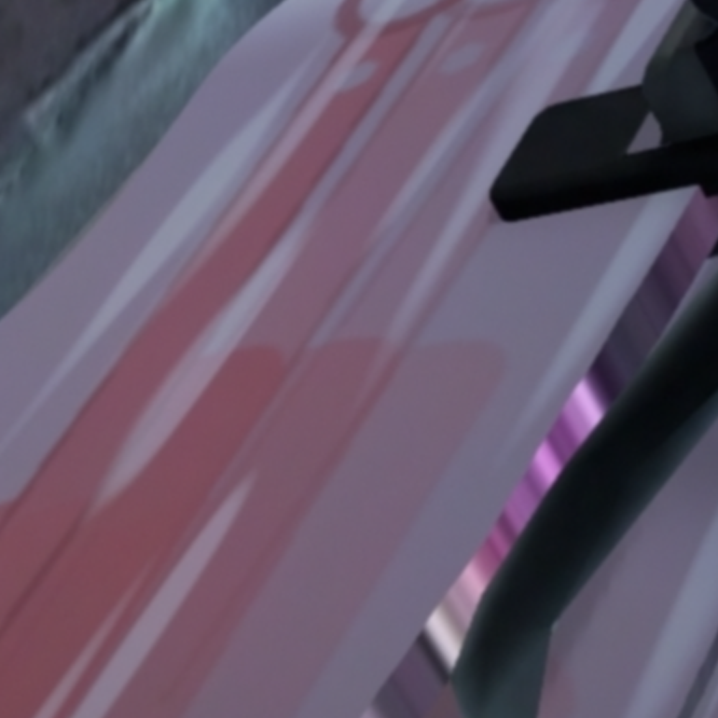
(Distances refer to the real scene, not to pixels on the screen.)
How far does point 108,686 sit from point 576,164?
0.299 ft

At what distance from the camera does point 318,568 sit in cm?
34.8

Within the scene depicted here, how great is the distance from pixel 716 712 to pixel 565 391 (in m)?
0.079

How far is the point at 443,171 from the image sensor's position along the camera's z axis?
1.371ft

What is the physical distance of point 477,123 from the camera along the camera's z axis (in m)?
0.425

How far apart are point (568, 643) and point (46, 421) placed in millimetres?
75

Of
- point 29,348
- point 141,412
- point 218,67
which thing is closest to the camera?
point 141,412

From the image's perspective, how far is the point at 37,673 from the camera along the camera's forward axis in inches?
14.14

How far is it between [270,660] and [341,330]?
0.068m

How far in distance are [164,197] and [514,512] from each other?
0.132 metres

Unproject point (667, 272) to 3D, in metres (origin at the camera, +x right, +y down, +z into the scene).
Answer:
(0.037, -0.010, 0.370)

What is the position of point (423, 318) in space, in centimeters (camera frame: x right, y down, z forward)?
(0.8, -0.5, 38.5)

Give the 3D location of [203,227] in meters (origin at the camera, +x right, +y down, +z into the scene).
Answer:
(-0.022, -0.019, 0.441)

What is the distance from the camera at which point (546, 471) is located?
1.135 ft

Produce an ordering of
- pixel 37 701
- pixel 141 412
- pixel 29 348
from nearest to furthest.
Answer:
pixel 37 701
pixel 141 412
pixel 29 348

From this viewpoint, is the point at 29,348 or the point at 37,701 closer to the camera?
the point at 37,701

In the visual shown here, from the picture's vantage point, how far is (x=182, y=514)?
0.374m

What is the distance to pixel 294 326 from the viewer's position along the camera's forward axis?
401 millimetres

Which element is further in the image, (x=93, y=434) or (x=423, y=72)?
(x=423, y=72)

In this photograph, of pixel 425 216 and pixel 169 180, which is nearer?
pixel 425 216

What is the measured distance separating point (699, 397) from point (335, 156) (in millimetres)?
285

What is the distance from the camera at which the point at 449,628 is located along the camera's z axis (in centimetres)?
33.0

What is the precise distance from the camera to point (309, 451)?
1.217 feet
